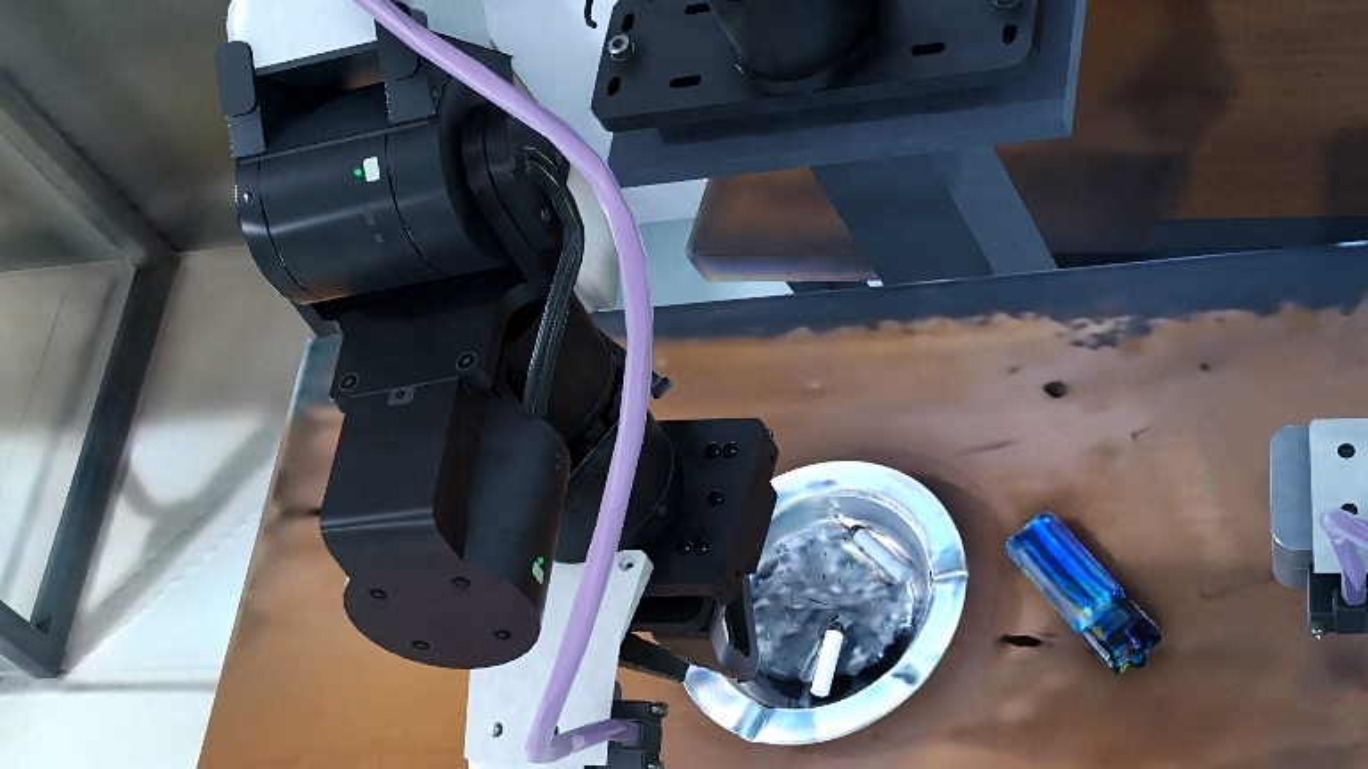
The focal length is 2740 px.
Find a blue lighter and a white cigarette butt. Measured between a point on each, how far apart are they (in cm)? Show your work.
Blue lighter: pixel (1069, 581), depth ≈ 100.1 cm
White cigarette butt: pixel (825, 675), depth ≈ 102.0 cm
Difference across the image ≈ 9.5 cm
Depth difference = 102.0 − 100.1 = 1.9 cm
Distance = √(difference across the image² + depth difference²) = √(9.5² + 1.9²) = 9.7 cm
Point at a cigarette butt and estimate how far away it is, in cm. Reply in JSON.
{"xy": [870, 543], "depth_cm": 104.7}
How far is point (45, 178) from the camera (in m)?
2.088
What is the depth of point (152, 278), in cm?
217.0
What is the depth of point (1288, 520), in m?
0.773
